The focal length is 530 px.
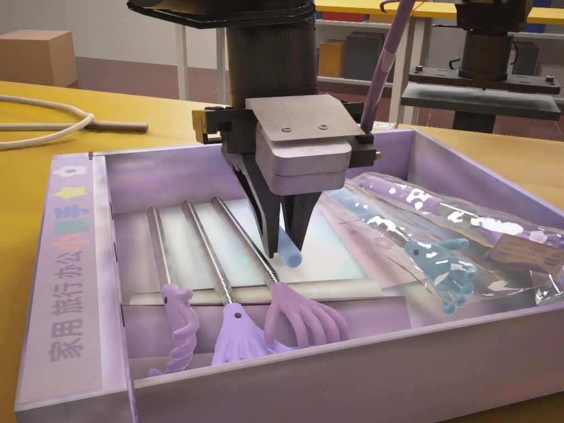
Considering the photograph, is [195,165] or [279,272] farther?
[195,165]

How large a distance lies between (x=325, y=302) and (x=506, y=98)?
59.2 centimetres

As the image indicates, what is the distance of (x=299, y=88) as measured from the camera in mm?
324

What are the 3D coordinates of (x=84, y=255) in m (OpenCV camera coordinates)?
(-0.099, 0.022, 0.269)

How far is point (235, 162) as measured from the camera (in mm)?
342

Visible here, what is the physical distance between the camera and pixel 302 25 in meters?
0.319

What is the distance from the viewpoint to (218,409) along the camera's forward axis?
0.669 ft

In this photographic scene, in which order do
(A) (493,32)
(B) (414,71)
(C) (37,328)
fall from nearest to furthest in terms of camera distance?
1. (C) (37,328)
2. (A) (493,32)
3. (B) (414,71)

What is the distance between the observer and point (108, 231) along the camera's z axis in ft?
0.961

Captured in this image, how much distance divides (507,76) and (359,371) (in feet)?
2.181

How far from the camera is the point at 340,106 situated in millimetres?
301

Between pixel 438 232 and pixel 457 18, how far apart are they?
434 mm

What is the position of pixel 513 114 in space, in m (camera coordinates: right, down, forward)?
(0.315, -0.133, 0.727)

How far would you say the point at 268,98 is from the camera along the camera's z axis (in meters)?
0.311

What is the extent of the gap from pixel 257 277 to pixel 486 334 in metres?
0.157

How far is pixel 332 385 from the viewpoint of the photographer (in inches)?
8.53

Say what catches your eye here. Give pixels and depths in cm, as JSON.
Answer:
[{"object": "lilac back scratcher", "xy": [232, 339], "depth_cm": 26.4}, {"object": "white cable", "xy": [113, 127], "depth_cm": 63.6}, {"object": "blue cylinder", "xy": [292, 261], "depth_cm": 35.5}, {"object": "packed back scratcher", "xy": [428, 259], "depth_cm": 30.4}]

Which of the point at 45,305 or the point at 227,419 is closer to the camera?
the point at 227,419
